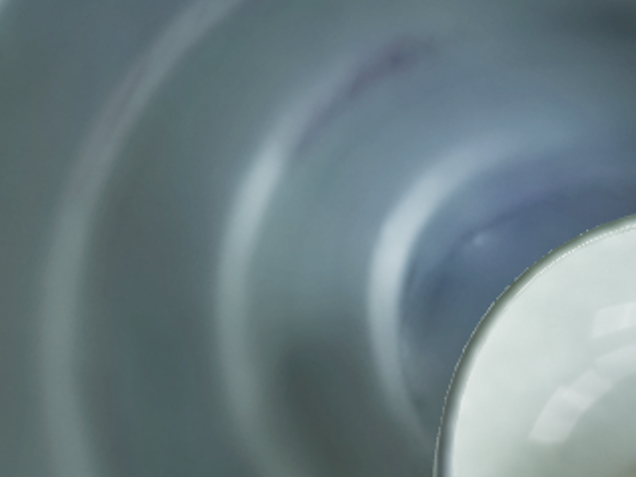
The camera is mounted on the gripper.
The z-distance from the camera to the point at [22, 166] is 35.2 cm.
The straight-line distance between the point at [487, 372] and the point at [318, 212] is 9.9 cm.
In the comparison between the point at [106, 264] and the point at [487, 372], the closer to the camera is the point at [487, 372].
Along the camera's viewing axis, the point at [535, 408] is 31.0 cm out.
